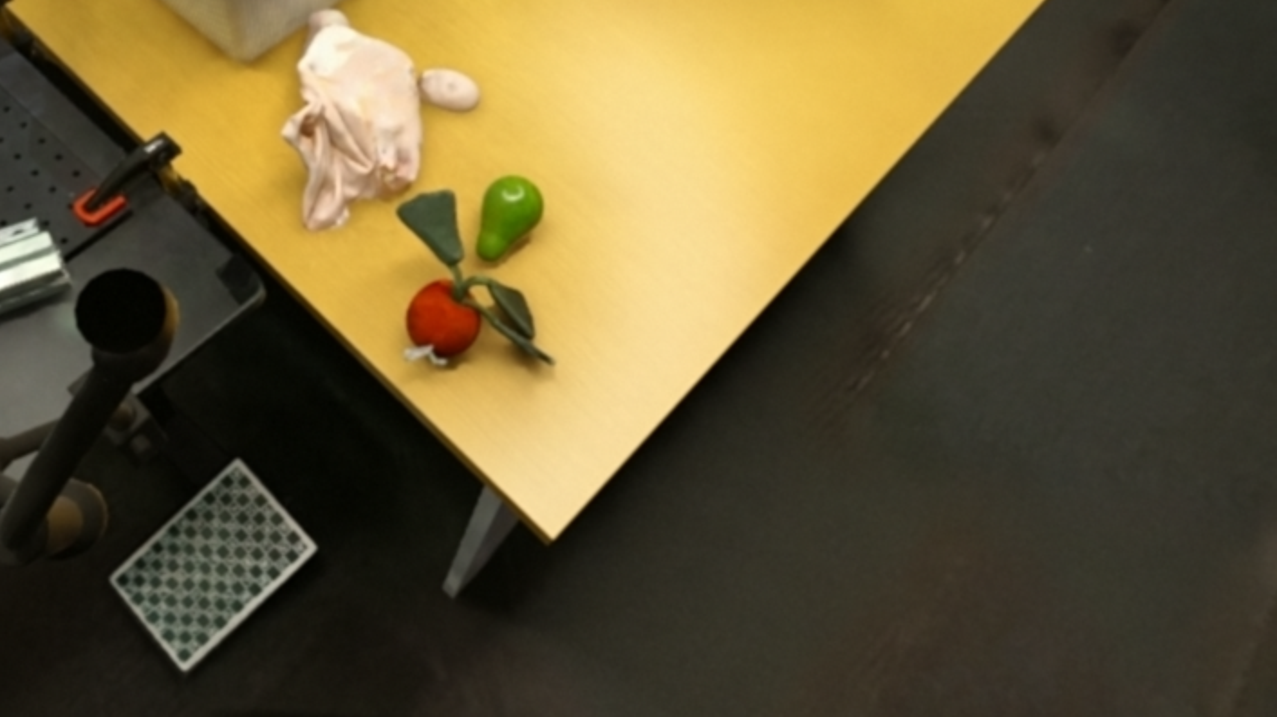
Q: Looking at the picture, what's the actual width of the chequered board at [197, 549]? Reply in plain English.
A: In reality, the chequered board at [197, 549] is 0.274 meters wide.
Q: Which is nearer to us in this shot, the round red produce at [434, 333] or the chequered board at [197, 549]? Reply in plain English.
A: The round red produce at [434, 333] and the chequered board at [197, 549] differ in depth, and the closer of them is the round red produce.
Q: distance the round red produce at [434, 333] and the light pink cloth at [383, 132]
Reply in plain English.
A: The round red produce at [434, 333] and the light pink cloth at [383, 132] sit about 0.239 meters from each other.
